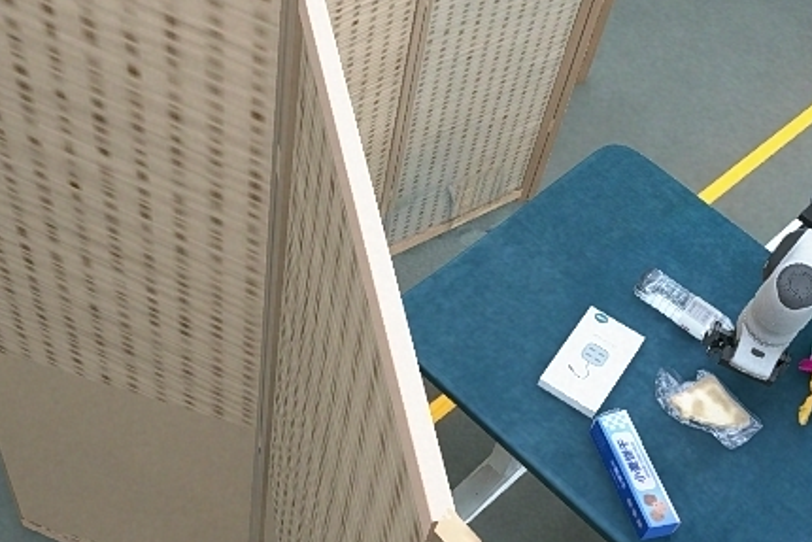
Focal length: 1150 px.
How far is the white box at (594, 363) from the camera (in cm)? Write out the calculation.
Physical size ≈ 11.2 cm
Edges: (564, 343), (618, 379)
Size in pixels = √((618 − 564)² + (379 − 343)²) = 65 px
Distance from the camera = focal length × physical size ÷ size in pixels = 1150 × 11.2 ÷ 65 = 198.2 cm
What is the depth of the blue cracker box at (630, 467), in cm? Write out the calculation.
Physical size ≈ 22.0 cm
Edges: (604, 412), (662, 535)
Size in pixels = √((662 − 604)² + (535 − 412)²) = 136 px
Distance from the camera = focal length × physical size ÷ size in pixels = 1150 × 22.0 ÷ 136 = 186.0 cm
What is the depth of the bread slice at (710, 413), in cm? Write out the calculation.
Physical size ≈ 18.6 cm
Edges: (664, 367), (742, 444)
Size in pixels = √((742 − 664)² + (444 − 367)²) = 110 px
Distance from the camera = focal length × physical size ÷ size in pixels = 1150 × 18.6 ÷ 110 = 194.5 cm
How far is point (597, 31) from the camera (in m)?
3.344
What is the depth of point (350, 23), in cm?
215.3
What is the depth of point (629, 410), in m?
1.987
